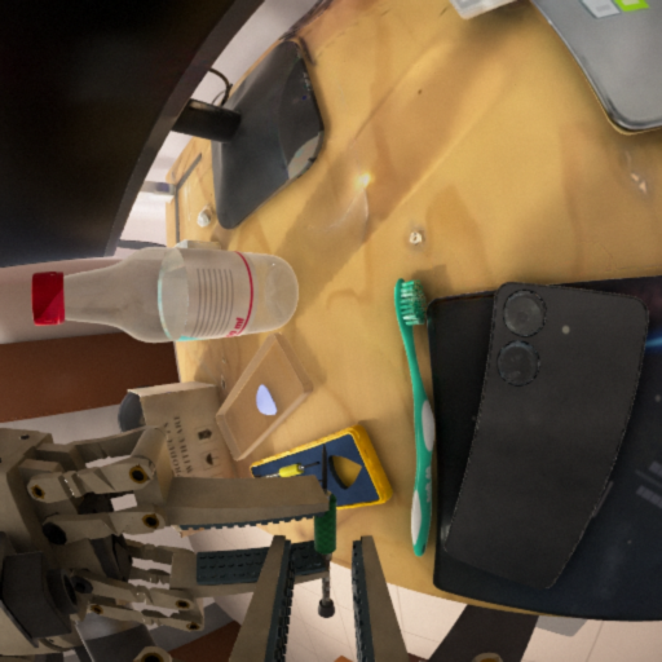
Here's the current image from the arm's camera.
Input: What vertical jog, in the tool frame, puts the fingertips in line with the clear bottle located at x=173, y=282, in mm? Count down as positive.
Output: -103
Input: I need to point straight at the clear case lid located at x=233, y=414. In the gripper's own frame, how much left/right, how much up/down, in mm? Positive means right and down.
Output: -108, +41
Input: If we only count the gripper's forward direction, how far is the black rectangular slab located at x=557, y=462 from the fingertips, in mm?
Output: 28
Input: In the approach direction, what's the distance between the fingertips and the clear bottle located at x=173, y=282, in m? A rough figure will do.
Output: 0.09
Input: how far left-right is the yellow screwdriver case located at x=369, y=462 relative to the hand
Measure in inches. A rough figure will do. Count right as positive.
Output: +1
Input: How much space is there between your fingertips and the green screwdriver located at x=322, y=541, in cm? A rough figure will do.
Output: 2
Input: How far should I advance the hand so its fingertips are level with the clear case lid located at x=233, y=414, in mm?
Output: 250
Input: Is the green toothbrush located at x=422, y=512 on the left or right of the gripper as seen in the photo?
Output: right
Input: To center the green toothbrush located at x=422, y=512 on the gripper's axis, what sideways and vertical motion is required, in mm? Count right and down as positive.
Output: +61, +42
